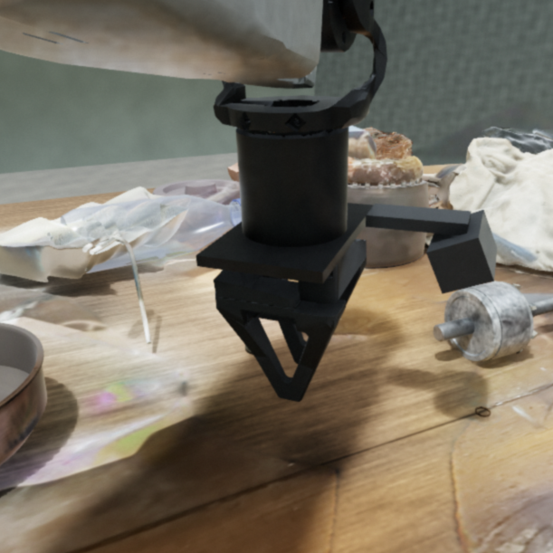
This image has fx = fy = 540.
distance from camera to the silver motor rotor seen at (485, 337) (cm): 36.7
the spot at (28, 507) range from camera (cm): 27.0
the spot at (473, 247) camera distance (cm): 24.1
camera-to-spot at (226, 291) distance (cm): 28.1
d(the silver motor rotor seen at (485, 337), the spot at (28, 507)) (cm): 29.3
